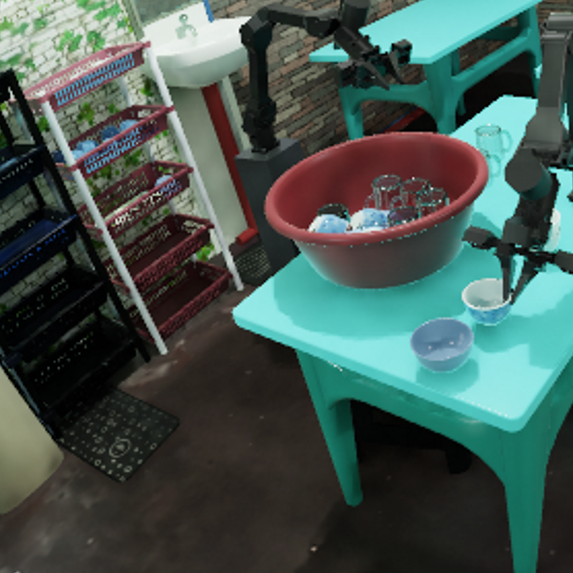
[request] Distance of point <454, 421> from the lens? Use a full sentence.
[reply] Measured from the camera, point <454, 421> is 3.7 feet away.
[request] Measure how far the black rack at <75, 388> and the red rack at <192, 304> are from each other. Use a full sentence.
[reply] Between the black rack at <75, 388> and the red rack at <192, 304>, the distance is 1.8 feet.
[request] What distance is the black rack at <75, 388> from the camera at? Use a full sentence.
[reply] Measured from the camera, the black rack at <75, 388> is 7.1 feet away.
